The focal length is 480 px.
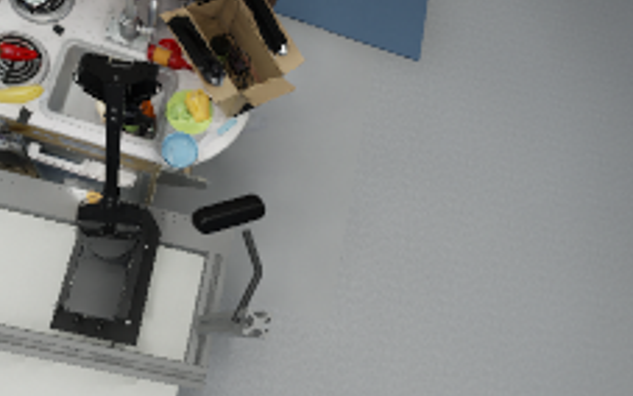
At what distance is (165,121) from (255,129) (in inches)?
27.74

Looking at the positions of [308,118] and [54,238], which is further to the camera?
[308,118]

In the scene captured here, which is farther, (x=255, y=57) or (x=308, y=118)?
(x=308, y=118)

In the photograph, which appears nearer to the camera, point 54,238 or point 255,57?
point 54,238

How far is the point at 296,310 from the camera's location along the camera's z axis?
156.0 centimetres

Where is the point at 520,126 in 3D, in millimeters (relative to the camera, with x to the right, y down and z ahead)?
(732, -270, 2115)

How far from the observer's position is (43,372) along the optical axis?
77.2 cm

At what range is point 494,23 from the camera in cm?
221.7

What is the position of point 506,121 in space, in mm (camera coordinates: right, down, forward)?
(678, -291, 2097)

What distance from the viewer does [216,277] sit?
915 mm

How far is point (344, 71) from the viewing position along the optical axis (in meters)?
1.88

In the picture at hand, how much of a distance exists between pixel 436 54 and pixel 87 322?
171.0 cm

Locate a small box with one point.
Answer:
(213, 20)

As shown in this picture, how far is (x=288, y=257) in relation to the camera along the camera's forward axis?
159.6 cm

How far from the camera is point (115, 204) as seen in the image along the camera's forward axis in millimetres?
688

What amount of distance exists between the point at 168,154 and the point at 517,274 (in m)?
1.42

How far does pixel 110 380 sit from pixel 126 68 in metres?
0.57

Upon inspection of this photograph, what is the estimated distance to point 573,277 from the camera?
201.1 centimetres
